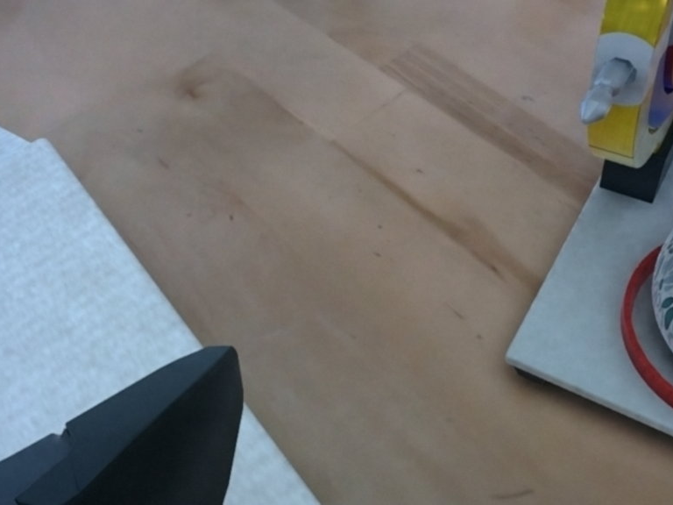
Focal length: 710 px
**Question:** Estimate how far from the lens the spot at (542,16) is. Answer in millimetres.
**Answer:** It's about 342 mm away.

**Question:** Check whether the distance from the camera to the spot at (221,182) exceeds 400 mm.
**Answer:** nope

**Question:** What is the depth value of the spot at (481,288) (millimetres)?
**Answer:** Close to 255 mm.

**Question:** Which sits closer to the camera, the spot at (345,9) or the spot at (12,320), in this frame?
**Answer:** Should be the spot at (12,320).

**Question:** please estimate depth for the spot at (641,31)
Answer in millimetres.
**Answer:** Its depth is about 144 mm.

